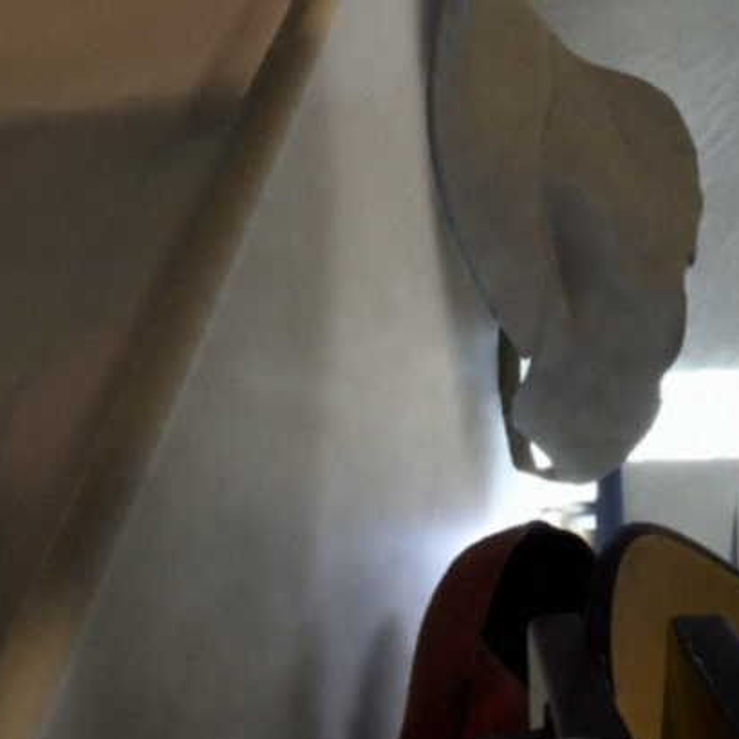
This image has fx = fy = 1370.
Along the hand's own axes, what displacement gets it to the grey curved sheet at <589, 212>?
4.8 centimetres right, 2.7 centimetres up, 33.9 centimetres forward
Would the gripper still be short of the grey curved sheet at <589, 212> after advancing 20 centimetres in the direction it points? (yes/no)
yes
